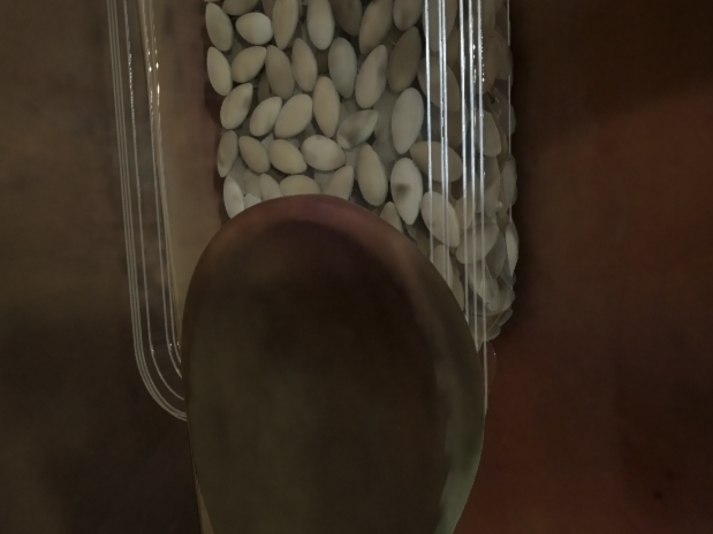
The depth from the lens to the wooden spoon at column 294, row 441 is 13.1 cm.
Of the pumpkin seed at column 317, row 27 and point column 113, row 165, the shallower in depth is the pumpkin seed at column 317, row 27.
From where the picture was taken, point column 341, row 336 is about 12.1 cm away.
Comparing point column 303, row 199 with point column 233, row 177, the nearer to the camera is point column 303, row 199.
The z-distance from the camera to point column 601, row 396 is 23.1 cm.
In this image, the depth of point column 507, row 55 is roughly 23.2 cm.
